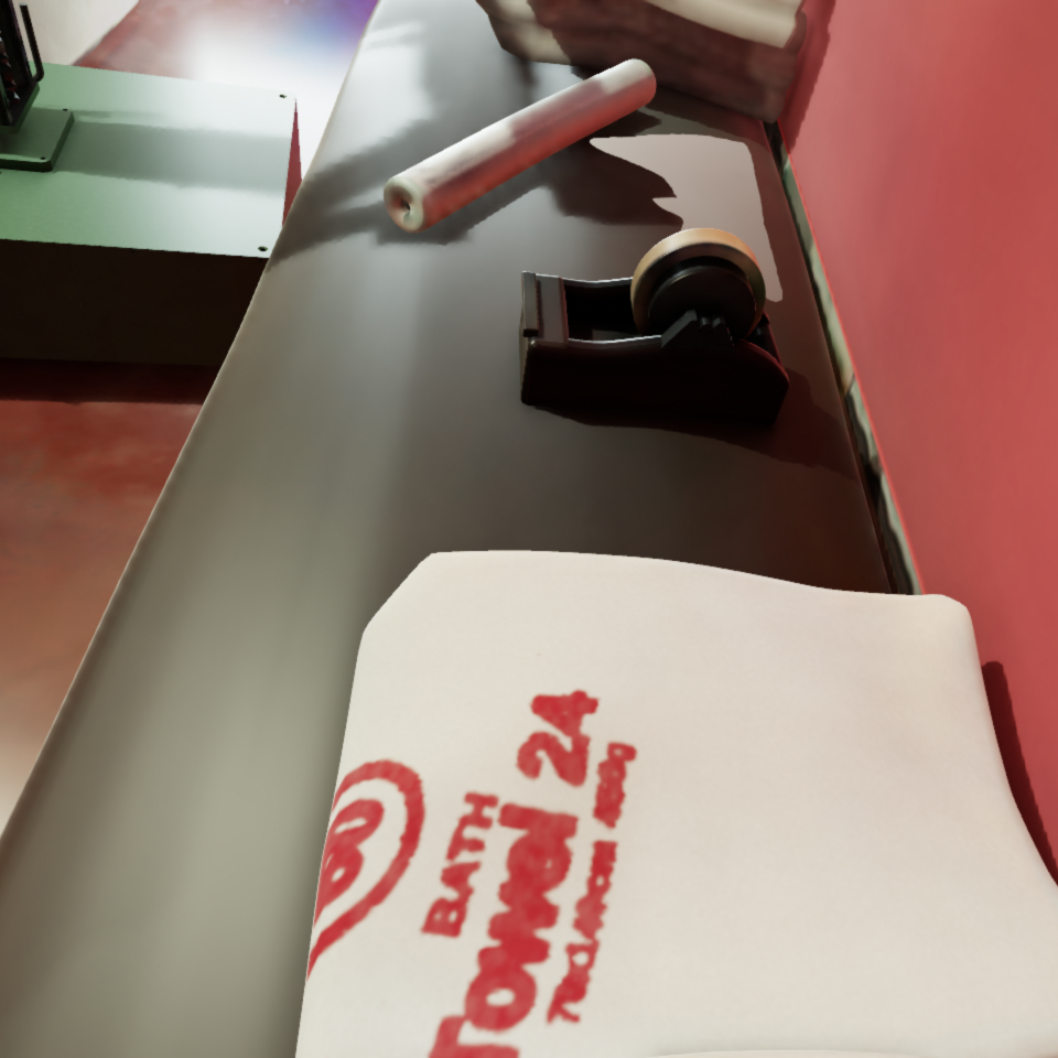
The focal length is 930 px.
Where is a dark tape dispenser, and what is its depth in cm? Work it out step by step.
Pixel: (585, 346)
Edges: (519, 336), (780, 358)
Apparent size = sqrt((780 - 519)**2 + (358 - 336)**2) = 262 px
Actual size ~ 18.5 cm
Depth = focal length * actual size / apparent size = 930 * 18.5 / 262 = 65.7 cm
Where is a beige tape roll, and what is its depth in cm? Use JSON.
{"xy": [730, 247], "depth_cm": 61.7}
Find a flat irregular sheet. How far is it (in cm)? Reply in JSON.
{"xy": [725, 180], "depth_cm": 94.9}
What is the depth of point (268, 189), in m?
1.372
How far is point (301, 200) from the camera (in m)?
0.872
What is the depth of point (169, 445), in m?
1.315
